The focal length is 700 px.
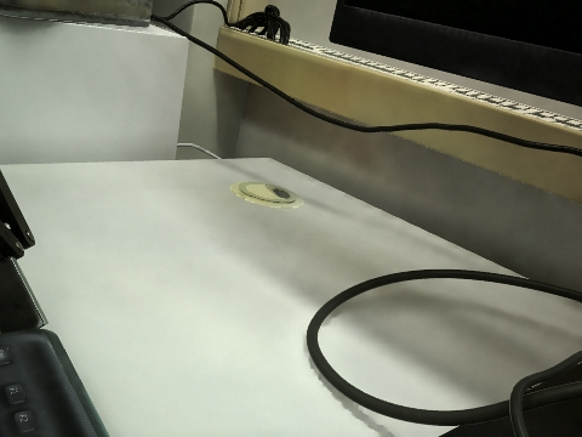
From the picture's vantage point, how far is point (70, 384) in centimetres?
29.8

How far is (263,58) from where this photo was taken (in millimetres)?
815

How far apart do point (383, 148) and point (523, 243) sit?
0.624 ft

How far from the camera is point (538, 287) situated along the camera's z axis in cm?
53.0

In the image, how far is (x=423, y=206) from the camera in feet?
2.483

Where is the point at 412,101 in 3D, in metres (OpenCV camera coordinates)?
(0.117, -0.113, 0.677)

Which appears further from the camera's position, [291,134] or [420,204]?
[291,134]

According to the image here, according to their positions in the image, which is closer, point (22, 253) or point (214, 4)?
point (22, 253)

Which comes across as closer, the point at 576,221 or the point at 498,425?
the point at 498,425

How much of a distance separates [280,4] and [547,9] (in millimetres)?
589

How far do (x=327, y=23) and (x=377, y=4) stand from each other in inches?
17.60

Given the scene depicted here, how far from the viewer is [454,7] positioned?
0.364 meters

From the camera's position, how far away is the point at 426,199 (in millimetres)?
754

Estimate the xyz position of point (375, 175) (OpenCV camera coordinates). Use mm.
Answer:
(96, -49, 799)

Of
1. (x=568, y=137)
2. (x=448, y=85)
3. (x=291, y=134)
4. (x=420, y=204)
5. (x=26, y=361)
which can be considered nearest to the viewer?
(x=26, y=361)

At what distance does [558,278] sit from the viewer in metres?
0.660

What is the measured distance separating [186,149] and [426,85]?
351 millimetres

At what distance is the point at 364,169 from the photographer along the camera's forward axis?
80.9 centimetres

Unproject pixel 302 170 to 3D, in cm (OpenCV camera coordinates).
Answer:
(1.4, -6.0, 87.7)

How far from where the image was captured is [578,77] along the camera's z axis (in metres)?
0.321

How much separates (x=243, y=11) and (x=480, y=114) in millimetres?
373

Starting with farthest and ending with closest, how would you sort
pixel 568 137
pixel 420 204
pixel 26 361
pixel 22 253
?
pixel 420 204
pixel 568 137
pixel 22 253
pixel 26 361

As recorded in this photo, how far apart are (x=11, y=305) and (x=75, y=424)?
3.57 inches
